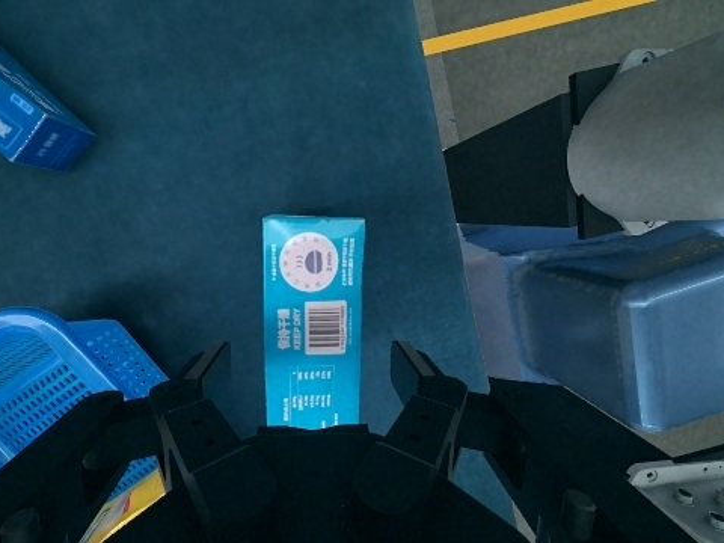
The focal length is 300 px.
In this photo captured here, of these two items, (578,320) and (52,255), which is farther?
(578,320)

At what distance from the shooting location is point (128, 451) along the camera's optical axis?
0.082 m

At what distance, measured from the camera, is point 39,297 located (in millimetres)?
259

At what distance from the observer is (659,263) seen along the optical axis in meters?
0.404

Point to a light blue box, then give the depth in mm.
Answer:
[315,323], 156 mm

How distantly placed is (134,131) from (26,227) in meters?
0.142

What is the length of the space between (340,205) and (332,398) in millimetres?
198

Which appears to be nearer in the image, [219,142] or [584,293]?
[219,142]

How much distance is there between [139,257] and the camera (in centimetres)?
27.3

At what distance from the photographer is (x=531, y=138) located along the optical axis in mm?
384

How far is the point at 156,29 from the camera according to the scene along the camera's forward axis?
244mm

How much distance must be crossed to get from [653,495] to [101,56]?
792mm

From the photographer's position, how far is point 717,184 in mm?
268

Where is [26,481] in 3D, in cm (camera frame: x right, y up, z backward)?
(-7.1, -4.5, -5.4)

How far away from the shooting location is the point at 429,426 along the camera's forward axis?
0.254 feet

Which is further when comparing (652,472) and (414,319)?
(652,472)

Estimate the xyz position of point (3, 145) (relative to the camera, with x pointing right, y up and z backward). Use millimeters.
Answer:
(-275, 96, -192)
